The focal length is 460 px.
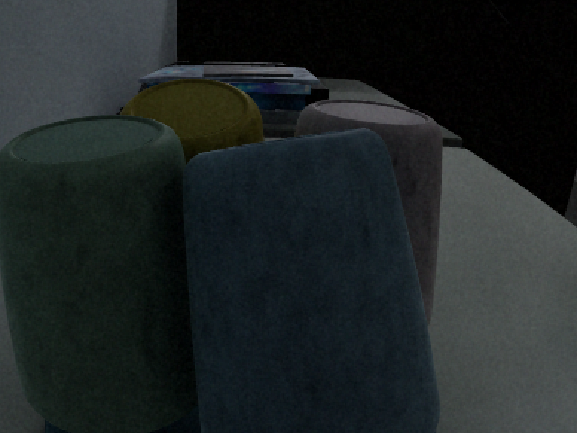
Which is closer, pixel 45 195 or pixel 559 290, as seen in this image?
pixel 45 195

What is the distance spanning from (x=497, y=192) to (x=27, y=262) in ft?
1.77

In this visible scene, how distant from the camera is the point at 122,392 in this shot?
119mm

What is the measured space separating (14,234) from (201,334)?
0.06m

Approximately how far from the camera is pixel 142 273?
11.3 cm

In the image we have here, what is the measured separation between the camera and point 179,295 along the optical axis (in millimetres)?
125

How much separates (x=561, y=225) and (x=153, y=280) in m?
0.47

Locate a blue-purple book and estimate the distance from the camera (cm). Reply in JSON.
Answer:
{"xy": [283, 87], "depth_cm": 70.9}

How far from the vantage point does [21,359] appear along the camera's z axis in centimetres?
12.0

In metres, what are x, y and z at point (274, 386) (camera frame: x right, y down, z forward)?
(-0.003, 0.038, 0.098)

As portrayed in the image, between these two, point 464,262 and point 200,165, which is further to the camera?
point 464,262

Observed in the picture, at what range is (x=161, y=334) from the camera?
12.2cm

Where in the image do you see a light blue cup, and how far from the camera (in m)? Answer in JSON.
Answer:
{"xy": [280, 319], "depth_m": 0.096}

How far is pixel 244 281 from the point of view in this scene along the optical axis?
98 mm

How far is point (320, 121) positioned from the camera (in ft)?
0.52

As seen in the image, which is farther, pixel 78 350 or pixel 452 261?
pixel 452 261

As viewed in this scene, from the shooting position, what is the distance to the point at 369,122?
151 mm

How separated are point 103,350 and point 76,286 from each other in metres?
0.02

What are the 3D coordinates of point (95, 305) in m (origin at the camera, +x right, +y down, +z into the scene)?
(-0.049, 0.023, 0.109)
